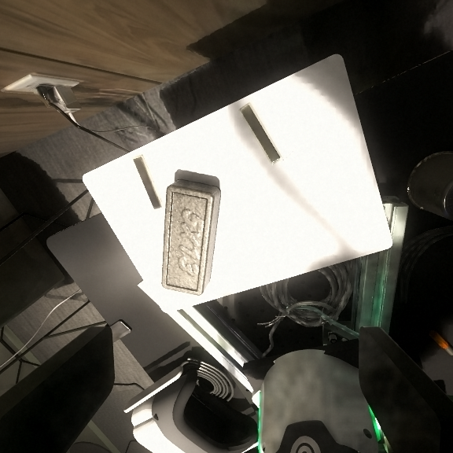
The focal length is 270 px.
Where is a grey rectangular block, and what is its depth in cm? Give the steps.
Location: (191, 261)
Edges: (181, 292), (195, 181)
Apparent span = sqrt((195 - 181)^2 + (292 - 181)^2) = 112 px
Physical span ≈ 13.0 cm
Distance from the camera = focal length * physical span / apparent span = 270 * 13.0 / 112 = 31.3 cm
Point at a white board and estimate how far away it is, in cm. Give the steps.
Location: (269, 219)
Edges: (132, 261), (367, 147)
Apparent span = sqrt((367 - 132)^2 + (261 - 147)^2) = 261 px
Physical span ≈ 30.1 cm
Distance from the camera = focal length * physical span / apparent span = 270 * 30.1 / 261 = 31.1 cm
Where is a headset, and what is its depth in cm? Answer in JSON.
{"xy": [220, 430], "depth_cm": 49.6}
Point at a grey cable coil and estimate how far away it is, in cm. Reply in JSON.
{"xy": [303, 318], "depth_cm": 38.6}
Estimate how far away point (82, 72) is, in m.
0.632
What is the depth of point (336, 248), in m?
0.300
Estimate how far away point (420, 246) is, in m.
0.346
